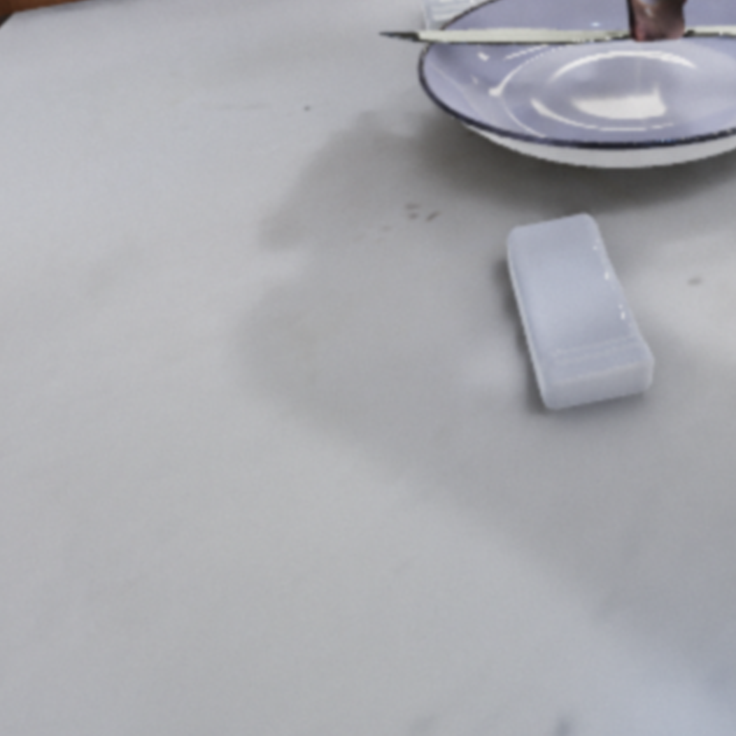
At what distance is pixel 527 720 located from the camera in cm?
17.2

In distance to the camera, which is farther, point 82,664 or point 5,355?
point 5,355

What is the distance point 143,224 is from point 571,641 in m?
0.252

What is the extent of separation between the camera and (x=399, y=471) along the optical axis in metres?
0.231

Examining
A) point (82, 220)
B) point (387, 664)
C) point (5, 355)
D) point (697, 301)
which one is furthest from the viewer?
point (82, 220)

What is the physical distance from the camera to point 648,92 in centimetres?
33.1

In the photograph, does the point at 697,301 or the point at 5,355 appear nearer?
the point at 697,301

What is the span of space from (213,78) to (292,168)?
135 millimetres

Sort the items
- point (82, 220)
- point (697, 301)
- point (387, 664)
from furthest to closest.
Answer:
point (82, 220) → point (697, 301) → point (387, 664)

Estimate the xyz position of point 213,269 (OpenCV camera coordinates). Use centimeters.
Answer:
(-6.0, -3.6, 31.7)

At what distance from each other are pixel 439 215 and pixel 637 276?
3.30 inches

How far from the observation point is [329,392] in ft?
0.847

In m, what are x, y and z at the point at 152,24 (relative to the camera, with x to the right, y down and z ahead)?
(-0.163, -0.238, 0.557)

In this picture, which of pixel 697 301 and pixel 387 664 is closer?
pixel 387 664

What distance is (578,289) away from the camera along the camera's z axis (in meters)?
0.244

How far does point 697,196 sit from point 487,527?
0.161 metres

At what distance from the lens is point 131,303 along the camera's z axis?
31.0 centimetres

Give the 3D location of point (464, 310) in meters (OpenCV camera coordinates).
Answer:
(0.032, -0.019, 0.273)

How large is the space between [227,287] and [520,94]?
156mm

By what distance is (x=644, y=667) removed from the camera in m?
0.174

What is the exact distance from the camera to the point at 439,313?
0.275 metres

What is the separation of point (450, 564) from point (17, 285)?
225mm

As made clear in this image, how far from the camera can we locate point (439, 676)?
18.4 cm
